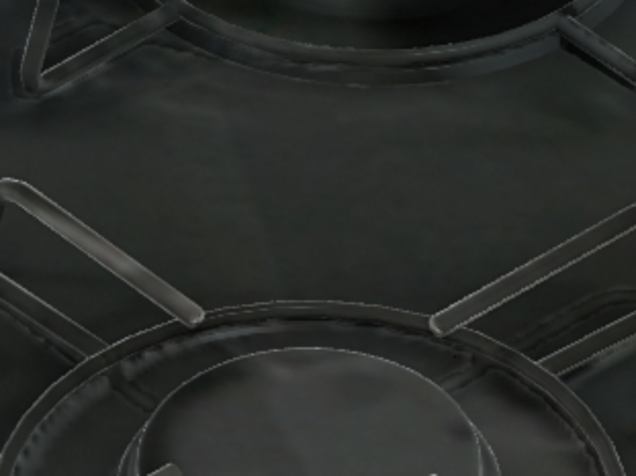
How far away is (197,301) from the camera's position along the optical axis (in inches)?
40.81

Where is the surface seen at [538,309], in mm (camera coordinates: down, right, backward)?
(16, 50, -1034)

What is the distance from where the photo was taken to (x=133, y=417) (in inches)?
39.45

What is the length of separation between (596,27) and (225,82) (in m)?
0.094

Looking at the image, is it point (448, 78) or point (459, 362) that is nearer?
point (459, 362)

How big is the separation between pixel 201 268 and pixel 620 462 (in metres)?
0.115

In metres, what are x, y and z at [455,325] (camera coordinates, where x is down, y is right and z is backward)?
(0.019, 0.029, -0.974)

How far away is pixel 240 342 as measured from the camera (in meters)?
1.023

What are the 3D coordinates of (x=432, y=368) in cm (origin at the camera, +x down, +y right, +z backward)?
(2.9, 2.5, -101.6)

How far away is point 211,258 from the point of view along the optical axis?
1.049 meters

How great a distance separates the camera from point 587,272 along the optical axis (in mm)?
1045

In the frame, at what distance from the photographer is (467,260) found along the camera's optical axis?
104.9 cm

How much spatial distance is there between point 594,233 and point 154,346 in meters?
0.103

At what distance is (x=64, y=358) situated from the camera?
102.0 cm

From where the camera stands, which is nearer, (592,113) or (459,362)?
(459,362)

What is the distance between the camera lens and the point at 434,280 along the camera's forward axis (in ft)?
3.421

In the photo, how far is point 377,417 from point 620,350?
0.076 m

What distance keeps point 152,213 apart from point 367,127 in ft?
0.200

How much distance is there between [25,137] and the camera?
108.7cm

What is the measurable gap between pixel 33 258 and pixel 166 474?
0.130m
